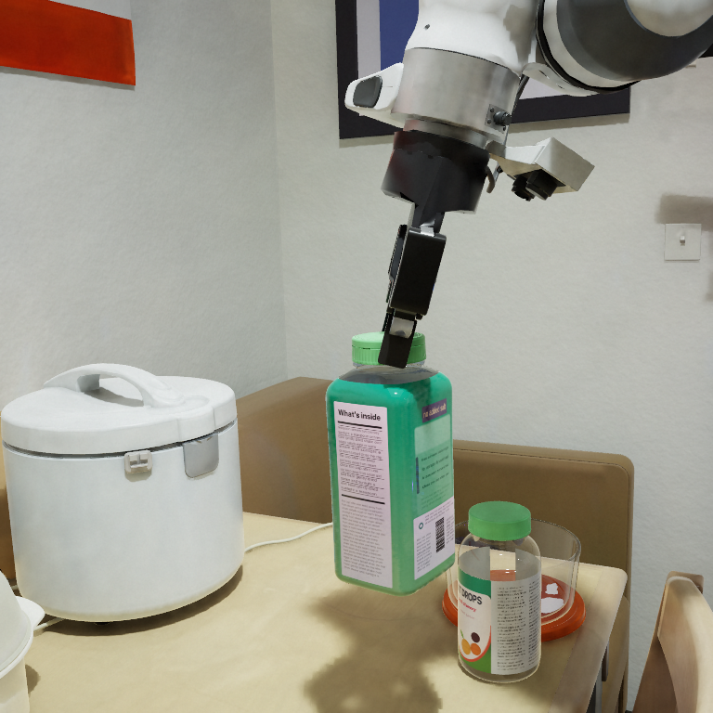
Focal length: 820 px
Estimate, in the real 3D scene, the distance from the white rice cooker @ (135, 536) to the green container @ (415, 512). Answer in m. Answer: 0.38
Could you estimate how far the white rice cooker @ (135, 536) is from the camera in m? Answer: 0.86
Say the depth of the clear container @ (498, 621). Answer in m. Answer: 0.76
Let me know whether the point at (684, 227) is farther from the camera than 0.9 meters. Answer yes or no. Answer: Yes.
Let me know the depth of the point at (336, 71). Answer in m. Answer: 1.88
